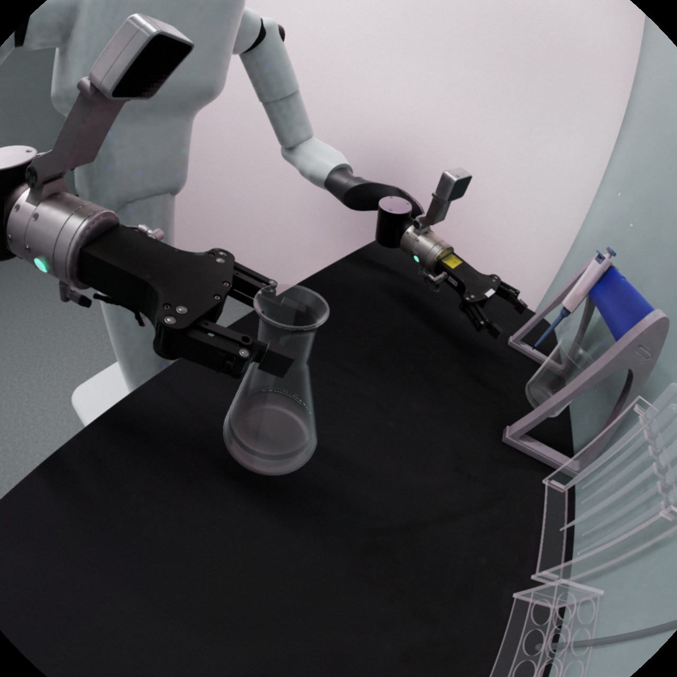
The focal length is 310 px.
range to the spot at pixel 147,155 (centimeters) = 32.6
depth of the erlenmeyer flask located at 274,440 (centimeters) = 21.4
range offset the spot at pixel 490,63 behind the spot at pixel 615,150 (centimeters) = 9.0
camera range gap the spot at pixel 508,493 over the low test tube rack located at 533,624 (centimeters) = 16.0
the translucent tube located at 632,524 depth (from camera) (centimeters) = 15.3
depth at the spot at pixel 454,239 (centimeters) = 107.5
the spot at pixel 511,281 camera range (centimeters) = 103.1
